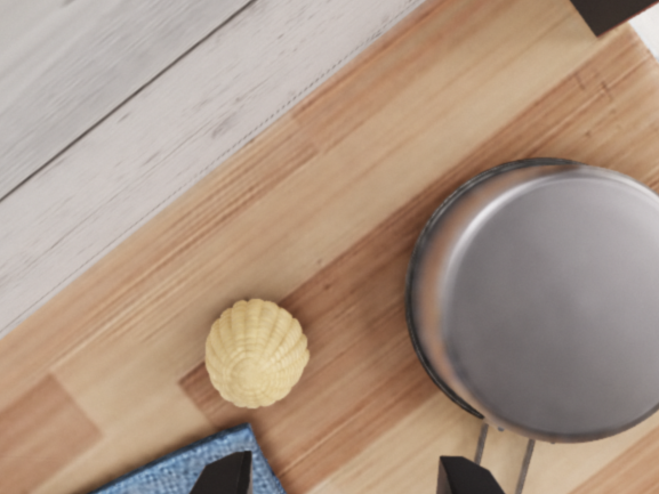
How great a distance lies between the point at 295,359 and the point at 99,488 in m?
0.088

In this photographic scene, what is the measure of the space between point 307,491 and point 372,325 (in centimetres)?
6.4

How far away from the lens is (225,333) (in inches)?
7.44

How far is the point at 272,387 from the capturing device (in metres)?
0.180

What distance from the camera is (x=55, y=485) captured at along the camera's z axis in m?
0.215

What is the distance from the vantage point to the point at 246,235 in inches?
8.43

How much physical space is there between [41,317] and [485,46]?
181mm

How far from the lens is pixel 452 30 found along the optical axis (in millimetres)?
215

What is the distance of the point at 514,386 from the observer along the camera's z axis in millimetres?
192

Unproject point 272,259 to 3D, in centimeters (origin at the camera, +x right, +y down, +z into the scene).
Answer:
(-2.0, 0.4, 21.5)

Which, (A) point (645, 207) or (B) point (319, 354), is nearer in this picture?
(A) point (645, 207)

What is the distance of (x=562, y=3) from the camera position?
8.51 inches

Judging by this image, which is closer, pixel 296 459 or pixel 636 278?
pixel 636 278

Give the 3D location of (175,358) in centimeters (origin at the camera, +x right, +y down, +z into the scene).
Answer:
(-5.4, 3.9, 21.5)

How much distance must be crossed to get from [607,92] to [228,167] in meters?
0.135

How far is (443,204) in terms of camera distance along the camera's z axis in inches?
8.48
